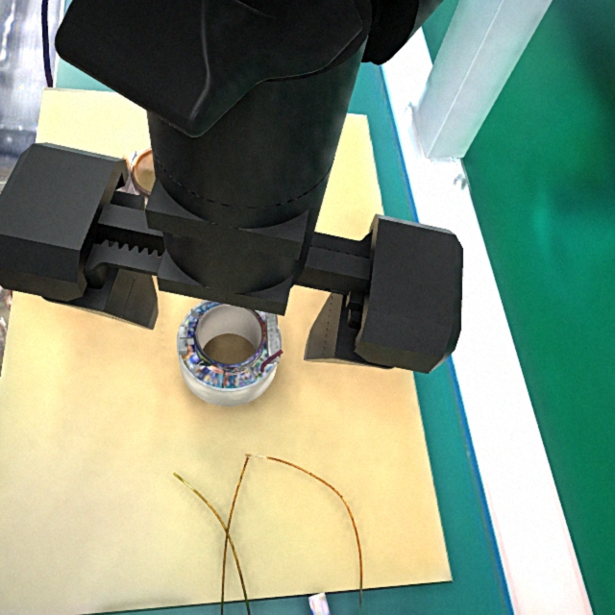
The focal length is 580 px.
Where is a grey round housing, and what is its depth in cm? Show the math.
Position in the image: (240, 376)
Endpoints: (177, 345), (276, 366)
Size in pixels = √((276 - 177)² + (366 - 345)²) = 101 px
Physical size ≈ 5.3 cm
Distance = focal length · physical size / size in pixels = 580 · 5.3 / 101 = 30.4 cm
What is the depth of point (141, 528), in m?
0.293
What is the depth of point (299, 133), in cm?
14.3
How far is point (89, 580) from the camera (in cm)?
28.0
